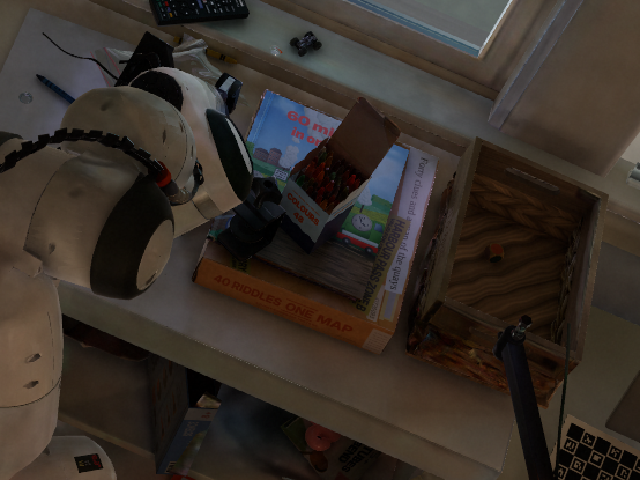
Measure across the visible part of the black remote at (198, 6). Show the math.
Real size ≈ 13.1 cm
Edge pixels: (151, 11), (245, 3)
Size in pixels = sqrt((245 - 151)^2 + (11 - 3)^2) = 94 px
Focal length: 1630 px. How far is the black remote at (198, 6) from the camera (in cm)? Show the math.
Depth = focal length * real size / size in pixels = 1630 * 13.1 / 94 = 227.2 cm
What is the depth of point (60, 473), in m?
1.594
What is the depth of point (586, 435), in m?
2.194
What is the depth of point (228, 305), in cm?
199.5
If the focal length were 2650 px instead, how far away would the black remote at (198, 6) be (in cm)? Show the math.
Depth = focal length * real size / size in pixels = 2650 * 13.1 / 94 = 369.3 cm
